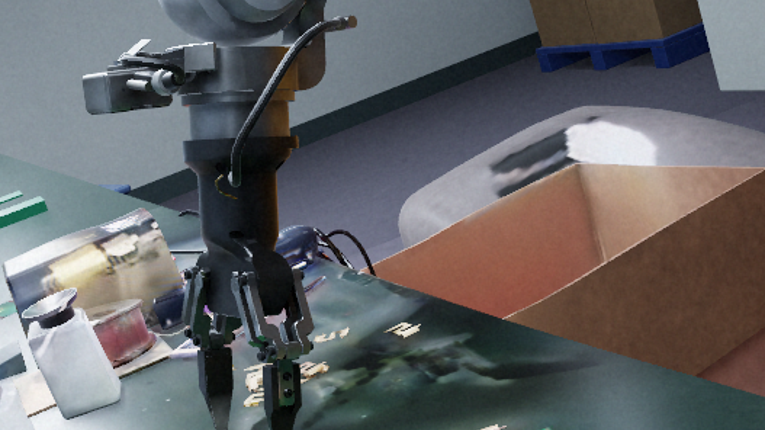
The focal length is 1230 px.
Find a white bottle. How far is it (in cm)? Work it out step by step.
Location: (92, 378)
Endpoints: (56, 326), (95, 409)
Apparent span = sqrt((95 - 56)^2 + (409 - 326)^2) = 92 px
True span ≈ 7.6 cm
Depth = focal length * true span / apparent span = 1230 * 7.6 / 92 = 101.6 cm
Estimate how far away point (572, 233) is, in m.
1.885
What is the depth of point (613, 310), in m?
1.462
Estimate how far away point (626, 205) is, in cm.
183.7
